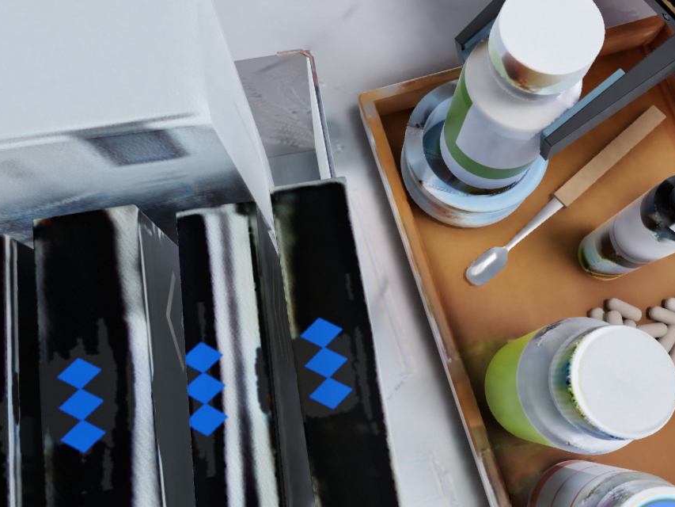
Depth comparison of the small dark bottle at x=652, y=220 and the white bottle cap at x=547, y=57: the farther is the small dark bottle.
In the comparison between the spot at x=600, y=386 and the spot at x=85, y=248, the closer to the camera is the spot at x=85, y=248.
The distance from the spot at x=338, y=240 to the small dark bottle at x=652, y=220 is 156 millimetres.
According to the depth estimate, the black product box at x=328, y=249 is 168 millimetres from the camera.
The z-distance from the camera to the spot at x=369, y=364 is 160 millimetres.
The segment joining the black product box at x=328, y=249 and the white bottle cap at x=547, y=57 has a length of 111 millimetres.
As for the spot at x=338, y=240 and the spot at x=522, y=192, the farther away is the spot at x=522, y=192.
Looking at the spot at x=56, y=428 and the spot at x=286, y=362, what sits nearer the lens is the spot at x=56, y=428.
